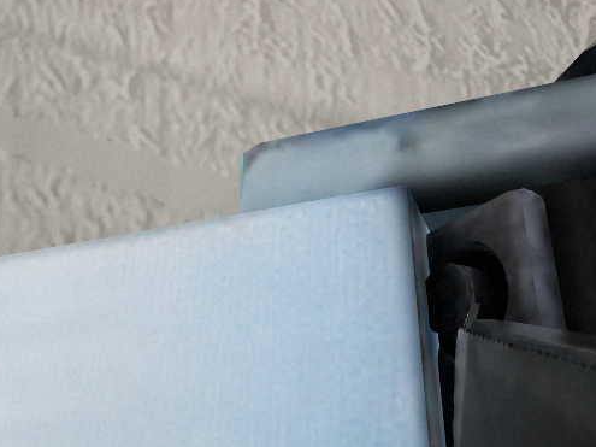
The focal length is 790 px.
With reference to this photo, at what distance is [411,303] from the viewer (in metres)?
0.087

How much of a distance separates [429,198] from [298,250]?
2.0 cm

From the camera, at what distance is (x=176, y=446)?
90 mm

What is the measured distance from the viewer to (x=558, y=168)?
0.325 feet

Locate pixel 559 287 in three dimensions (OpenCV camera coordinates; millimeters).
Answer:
(28, 7, 86)

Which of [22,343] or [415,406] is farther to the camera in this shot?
[22,343]

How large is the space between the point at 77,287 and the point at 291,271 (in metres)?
0.030

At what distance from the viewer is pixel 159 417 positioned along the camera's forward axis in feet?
0.301

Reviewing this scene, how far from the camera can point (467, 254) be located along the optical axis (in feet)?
0.316

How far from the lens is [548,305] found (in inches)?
3.32

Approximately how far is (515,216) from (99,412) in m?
0.054

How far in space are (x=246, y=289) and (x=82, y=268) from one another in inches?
0.97

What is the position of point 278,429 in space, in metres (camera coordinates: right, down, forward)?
(-0.002, 0.022, 0.086)

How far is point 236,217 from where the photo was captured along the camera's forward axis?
100 millimetres

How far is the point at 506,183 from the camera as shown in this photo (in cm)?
10.0

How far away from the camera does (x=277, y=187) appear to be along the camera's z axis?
112mm

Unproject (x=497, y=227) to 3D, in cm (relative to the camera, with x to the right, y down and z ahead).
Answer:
(2.3, 0.0, 9.1)

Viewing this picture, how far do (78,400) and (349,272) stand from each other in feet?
0.121

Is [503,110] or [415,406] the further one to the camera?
[503,110]
